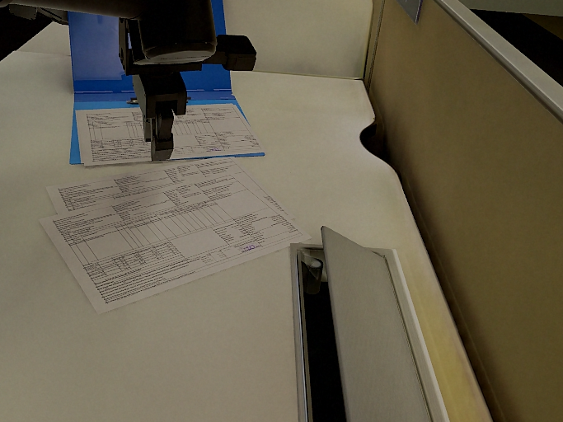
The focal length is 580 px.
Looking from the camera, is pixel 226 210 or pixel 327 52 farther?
pixel 327 52

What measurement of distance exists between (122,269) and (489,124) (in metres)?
0.459

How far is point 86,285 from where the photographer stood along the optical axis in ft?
2.165

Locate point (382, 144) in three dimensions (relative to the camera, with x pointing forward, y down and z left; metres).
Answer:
(1.176, -0.136, -0.208)

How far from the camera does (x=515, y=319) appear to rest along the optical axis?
55.8cm

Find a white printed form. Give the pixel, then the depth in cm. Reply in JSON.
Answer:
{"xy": [220, 218], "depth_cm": 80.1}

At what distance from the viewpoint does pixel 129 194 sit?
0.832m

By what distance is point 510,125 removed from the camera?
59.6 cm

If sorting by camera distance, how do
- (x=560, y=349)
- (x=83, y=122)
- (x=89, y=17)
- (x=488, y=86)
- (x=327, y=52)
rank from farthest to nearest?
(x=327, y=52) > (x=89, y=17) > (x=83, y=122) > (x=488, y=86) > (x=560, y=349)

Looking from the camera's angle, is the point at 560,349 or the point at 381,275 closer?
the point at 560,349

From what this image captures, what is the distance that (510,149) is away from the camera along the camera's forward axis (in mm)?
592

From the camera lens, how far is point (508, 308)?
0.575 m

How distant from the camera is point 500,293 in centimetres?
59.3

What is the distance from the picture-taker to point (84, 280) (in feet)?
2.187

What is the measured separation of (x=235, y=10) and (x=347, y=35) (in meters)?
0.260

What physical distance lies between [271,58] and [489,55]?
745mm

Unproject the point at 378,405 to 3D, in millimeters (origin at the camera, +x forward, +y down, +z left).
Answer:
(515, 175, -87)

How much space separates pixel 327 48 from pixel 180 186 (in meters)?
0.632
